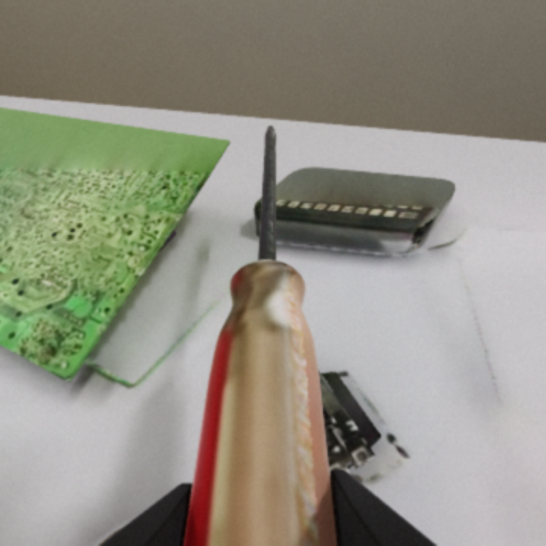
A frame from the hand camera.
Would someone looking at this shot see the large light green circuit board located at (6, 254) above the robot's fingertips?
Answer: Yes.
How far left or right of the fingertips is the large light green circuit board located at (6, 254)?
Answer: 6.7 in left, roughly.
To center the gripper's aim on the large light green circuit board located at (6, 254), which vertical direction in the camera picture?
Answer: Move the hand up.
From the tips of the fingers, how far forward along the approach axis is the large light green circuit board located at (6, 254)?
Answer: About 5.8 in, forward only.
